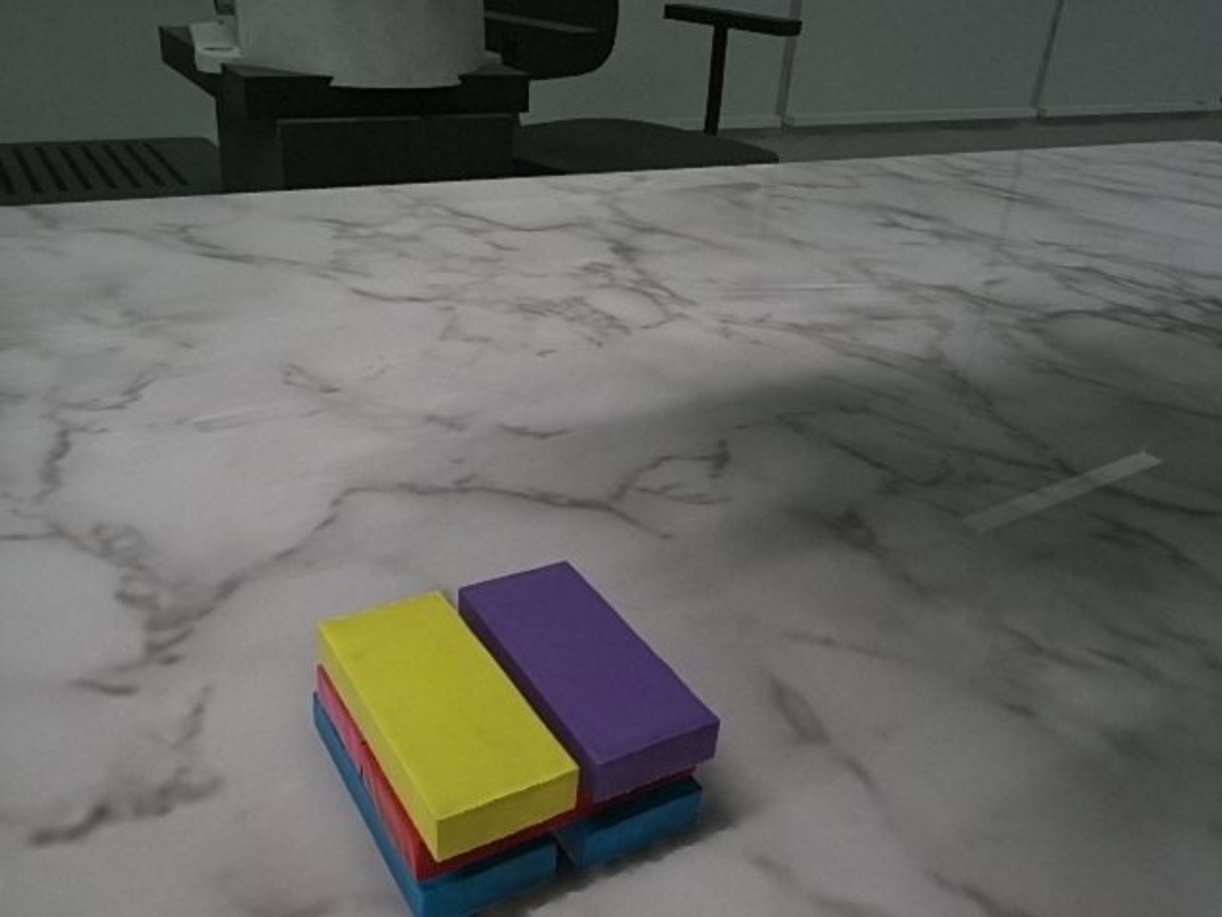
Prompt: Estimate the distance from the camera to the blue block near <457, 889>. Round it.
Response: I'd say 5 inches.

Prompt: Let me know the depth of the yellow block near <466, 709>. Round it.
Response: It's about 6 inches away.

